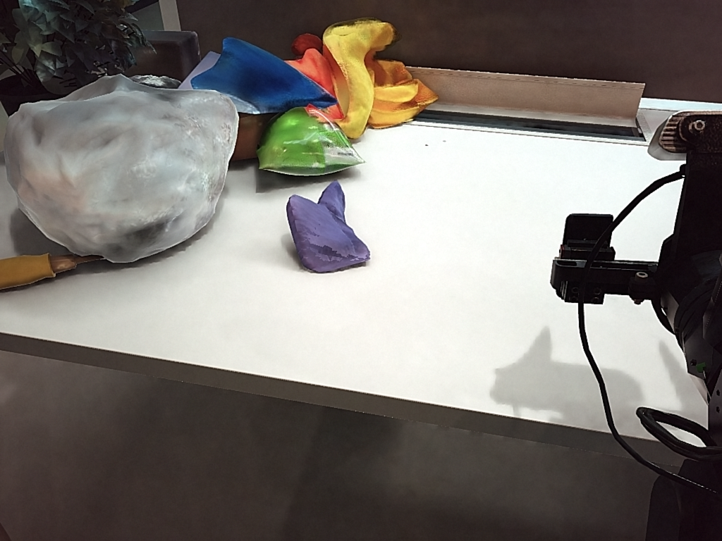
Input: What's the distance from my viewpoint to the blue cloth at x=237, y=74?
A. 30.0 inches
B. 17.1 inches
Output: A. 30.0 inches
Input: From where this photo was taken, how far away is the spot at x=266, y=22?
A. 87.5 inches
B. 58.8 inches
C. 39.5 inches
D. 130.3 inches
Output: C. 39.5 inches
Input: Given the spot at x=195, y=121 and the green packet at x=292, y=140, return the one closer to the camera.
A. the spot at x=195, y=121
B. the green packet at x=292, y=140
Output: A. the spot at x=195, y=121
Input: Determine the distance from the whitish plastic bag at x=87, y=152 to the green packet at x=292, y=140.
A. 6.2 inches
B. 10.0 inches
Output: B. 10.0 inches
